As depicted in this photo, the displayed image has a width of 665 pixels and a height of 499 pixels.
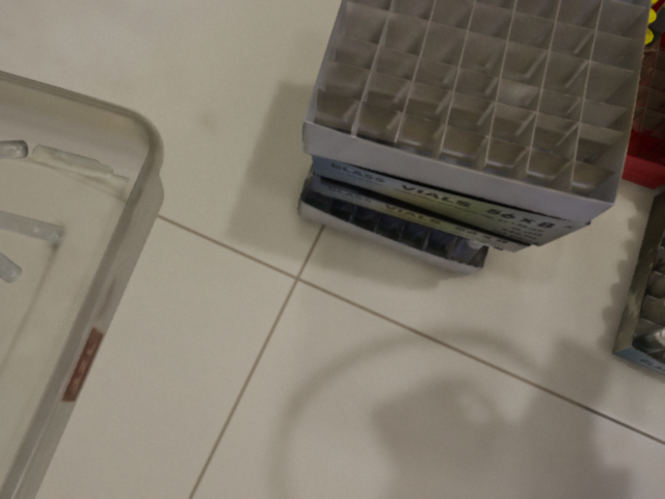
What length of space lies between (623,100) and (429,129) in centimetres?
9.9

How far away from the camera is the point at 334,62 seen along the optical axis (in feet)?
0.896

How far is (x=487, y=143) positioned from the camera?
262mm

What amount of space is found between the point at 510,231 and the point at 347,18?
5.72 inches

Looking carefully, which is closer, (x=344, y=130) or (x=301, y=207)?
(x=344, y=130)

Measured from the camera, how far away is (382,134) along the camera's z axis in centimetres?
28.9

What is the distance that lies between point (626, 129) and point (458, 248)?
0.175 meters

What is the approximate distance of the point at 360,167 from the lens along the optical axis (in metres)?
0.290

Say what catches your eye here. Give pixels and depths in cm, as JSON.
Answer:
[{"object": "glass vial", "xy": [8, 151], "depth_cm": 46.6}]

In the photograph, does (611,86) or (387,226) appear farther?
(387,226)

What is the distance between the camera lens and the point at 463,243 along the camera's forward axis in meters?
0.415

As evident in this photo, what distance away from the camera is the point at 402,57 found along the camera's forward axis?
0.280 meters

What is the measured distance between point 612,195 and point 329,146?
13.1 centimetres

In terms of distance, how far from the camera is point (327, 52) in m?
0.278

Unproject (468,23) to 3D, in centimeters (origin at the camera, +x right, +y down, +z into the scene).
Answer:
(6.7, -11.2, 28.5)

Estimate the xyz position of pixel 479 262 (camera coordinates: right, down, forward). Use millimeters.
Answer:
(112, 10, 438)

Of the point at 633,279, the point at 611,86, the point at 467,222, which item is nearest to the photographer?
the point at 611,86

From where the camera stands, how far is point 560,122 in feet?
0.880
